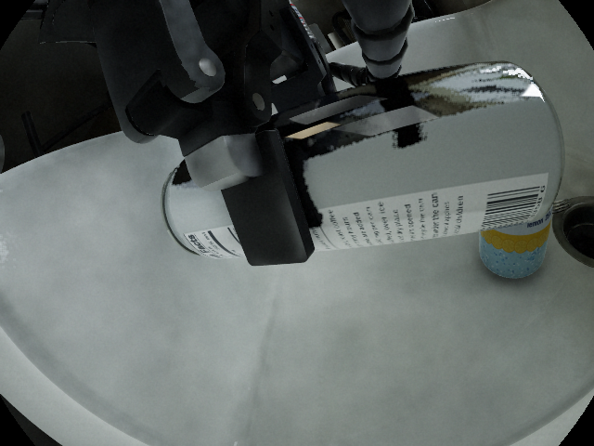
> Do you think the spot at pixel 217,411 or the can at 483,131 is closer to the camera?
can at 483,131
> Which one's further back, the spot at pixel 243,268 or the spot at pixel 360,400?
spot at pixel 243,268
> camera distance: the spot at pixel 249,203 less than the spot at pixel 137,246?
yep
> what is distance of the spot at pixel 391,334 to the camera
Give it in mm. Number only.
158
